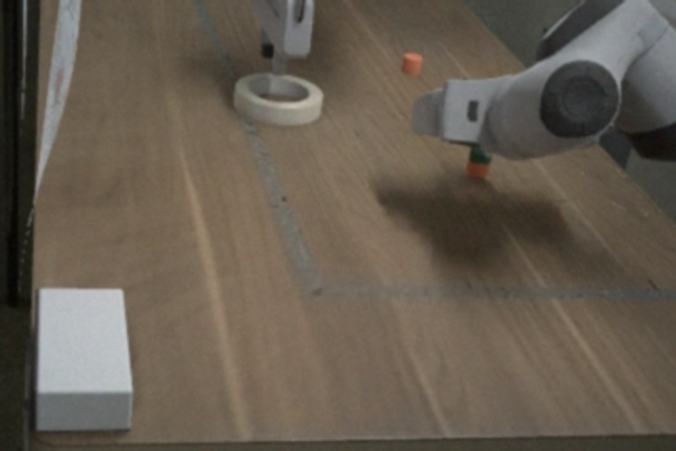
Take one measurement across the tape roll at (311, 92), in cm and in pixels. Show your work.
Real span ~ 11.3 cm
Edge pixels: (233, 96), (322, 103)
Span in pixels = sqrt((322 - 233)**2 + (103 - 96)**2) = 89 px
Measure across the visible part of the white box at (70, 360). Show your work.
Real span ~ 7.4 cm
Edge pixels: (33, 360), (130, 360)
Span in pixels = 130 - 33 = 97 px
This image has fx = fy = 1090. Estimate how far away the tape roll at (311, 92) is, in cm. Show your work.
Depth = focal length * real span / span in pixels = 1090 * 11.3 / 89 = 138.4 cm
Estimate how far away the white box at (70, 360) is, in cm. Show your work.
Depth = focal length * real span / span in pixels = 1090 * 7.4 / 97 = 83.2 cm
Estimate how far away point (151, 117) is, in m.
1.348
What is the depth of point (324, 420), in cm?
88.5
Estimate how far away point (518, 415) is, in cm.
91.9
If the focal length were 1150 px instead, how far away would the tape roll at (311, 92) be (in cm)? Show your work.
Depth = focal length * real span / span in pixels = 1150 * 11.3 / 89 = 146.0 cm
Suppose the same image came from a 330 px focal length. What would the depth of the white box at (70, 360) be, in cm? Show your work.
Depth = focal length * real span / span in pixels = 330 * 7.4 / 97 = 25.2 cm
